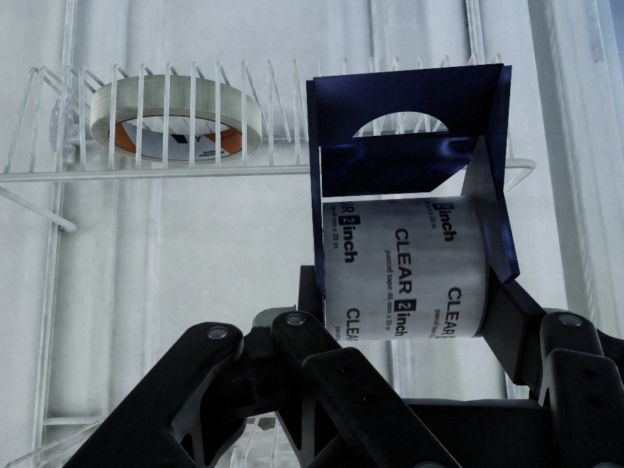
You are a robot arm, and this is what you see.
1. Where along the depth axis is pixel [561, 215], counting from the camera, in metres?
About 0.415 m from the camera.
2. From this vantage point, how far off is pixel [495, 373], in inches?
Maybe 13.3 in.
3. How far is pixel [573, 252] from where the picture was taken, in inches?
Roughly 16.0 in.
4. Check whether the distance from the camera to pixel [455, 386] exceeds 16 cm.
yes
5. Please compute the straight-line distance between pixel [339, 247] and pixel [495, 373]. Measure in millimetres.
I get 235 mm.
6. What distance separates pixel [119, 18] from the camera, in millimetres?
That's 400 mm.
